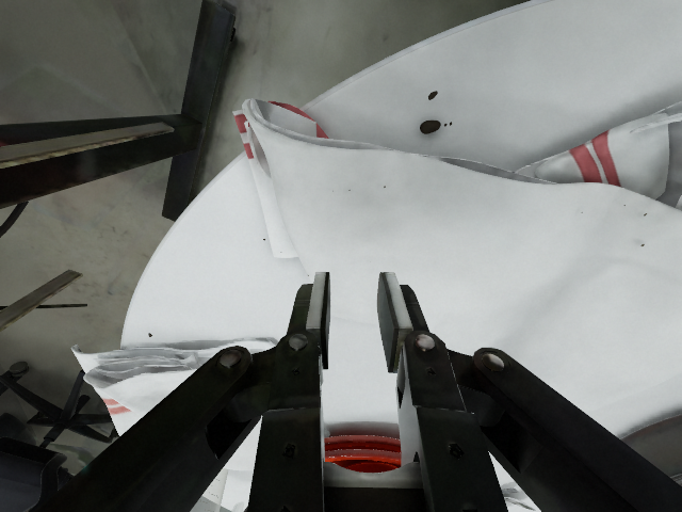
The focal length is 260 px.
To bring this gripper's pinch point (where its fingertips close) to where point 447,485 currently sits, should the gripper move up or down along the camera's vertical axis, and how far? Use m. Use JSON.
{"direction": "down", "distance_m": 0.024}

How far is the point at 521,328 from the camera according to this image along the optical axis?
18.3 centimetres

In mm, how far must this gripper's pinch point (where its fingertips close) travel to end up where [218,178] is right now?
116

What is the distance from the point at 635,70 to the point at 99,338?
6.031 ft

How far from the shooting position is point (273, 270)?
20.3 centimetres

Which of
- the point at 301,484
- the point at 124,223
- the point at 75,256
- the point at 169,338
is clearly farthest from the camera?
the point at 75,256

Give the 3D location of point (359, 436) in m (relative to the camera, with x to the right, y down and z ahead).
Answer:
(0.022, 0.212, 0.303)

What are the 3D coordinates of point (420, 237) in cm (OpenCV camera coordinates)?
(5.0, -1.2, 16.3)

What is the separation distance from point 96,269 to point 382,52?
1339 millimetres

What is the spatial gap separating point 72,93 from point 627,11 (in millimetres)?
1188

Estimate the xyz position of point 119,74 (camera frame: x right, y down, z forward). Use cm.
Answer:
(-63.6, -52.2, 74.3)

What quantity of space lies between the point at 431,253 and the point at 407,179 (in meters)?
0.06

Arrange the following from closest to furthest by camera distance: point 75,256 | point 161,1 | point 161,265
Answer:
point 161,265 → point 161,1 → point 75,256

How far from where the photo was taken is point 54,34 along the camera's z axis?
69.8 centimetres

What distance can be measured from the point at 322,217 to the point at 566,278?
15.7 cm

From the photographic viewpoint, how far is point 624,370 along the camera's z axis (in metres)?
0.15

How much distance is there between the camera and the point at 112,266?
106.7 cm

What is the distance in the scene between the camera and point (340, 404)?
11.71 inches

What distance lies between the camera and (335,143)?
119mm

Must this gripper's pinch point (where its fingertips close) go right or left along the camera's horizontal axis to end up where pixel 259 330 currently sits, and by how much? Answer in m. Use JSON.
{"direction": "left", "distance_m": 0.080}

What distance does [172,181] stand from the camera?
0.82 meters

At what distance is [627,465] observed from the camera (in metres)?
0.05

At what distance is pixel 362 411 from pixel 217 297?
0.21 m

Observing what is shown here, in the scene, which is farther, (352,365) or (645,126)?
(352,365)

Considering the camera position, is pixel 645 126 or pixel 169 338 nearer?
pixel 645 126

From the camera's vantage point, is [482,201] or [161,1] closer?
[482,201]

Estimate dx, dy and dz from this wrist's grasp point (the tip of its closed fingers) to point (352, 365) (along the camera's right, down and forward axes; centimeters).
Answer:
(0.5, 9.6, 14.1)
